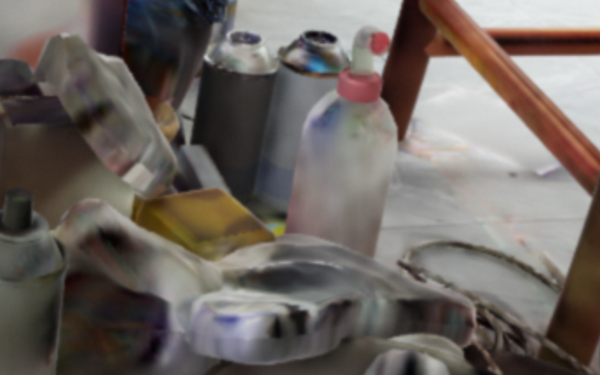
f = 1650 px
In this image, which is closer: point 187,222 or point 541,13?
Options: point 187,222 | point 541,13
point 187,222
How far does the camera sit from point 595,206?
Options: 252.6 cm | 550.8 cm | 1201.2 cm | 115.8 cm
115.8 cm
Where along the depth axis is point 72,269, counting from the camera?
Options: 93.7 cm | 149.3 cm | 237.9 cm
93.7 cm
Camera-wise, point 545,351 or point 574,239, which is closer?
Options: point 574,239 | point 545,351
point 545,351
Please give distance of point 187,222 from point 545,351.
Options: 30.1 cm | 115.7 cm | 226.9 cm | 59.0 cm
30.1 cm
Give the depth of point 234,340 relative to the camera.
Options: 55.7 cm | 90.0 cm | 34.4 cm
90.0 cm
